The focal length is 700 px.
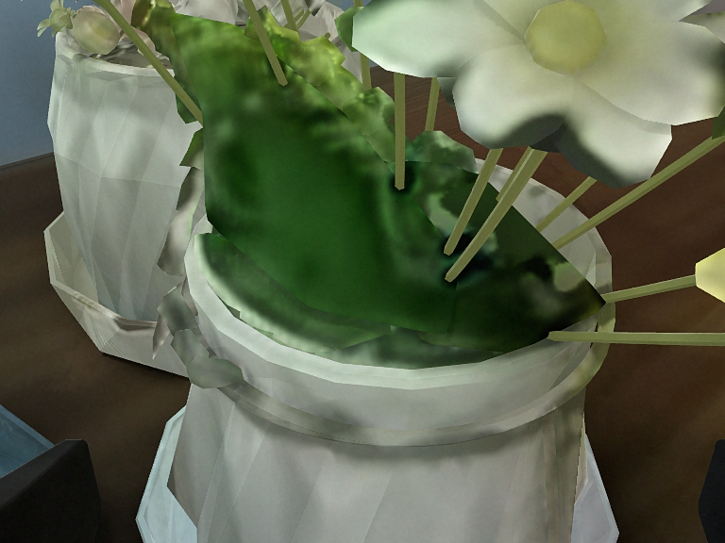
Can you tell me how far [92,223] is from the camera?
0.21 metres

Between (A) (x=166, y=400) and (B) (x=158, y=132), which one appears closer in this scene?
(B) (x=158, y=132)

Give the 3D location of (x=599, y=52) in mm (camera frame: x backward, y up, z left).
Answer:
(-54, 17, -18)

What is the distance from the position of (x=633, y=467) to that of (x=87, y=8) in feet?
0.64

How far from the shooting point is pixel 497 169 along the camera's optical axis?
15.3 centimetres

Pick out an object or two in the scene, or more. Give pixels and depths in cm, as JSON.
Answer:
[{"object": "white pot", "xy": [351, 419], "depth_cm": 10.8}]

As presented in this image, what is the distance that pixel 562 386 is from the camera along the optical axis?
11.1 centimetres

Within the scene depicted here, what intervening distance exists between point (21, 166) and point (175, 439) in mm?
214

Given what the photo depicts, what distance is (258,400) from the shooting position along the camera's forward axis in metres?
0.11

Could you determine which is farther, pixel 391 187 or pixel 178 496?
pixel 178 496

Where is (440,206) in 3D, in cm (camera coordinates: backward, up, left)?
(-11.5, 1.1, -1.3)

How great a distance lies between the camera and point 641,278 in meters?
0.26

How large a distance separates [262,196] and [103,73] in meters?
0.09

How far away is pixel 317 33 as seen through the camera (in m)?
0.24

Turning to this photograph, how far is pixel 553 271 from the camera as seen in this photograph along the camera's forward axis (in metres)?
0.11

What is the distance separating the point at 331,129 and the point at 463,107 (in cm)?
7.1

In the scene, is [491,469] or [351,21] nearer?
[351,21]

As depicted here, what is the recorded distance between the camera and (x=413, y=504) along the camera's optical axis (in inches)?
4.46
